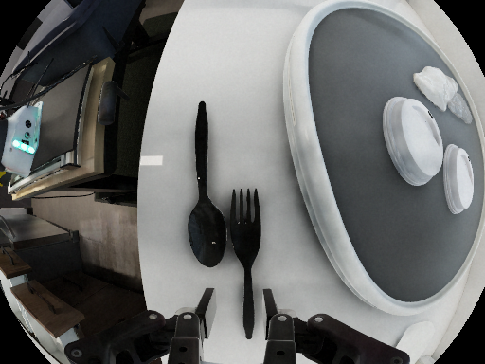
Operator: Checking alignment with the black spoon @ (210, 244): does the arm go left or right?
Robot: Left
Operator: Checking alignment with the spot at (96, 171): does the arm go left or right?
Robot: Left
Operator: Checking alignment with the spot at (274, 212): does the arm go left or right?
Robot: Right
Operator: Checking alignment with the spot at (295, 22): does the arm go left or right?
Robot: Right
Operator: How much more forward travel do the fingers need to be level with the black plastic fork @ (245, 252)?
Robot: 1 cm
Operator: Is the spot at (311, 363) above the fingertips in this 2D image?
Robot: No
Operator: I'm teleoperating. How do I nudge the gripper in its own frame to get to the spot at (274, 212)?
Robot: Right by 3 cm, up by 7 cm, forward by 2 cm
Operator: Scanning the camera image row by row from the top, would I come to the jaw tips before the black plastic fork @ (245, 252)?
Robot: No
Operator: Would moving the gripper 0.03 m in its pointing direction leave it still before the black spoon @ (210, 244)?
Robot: No
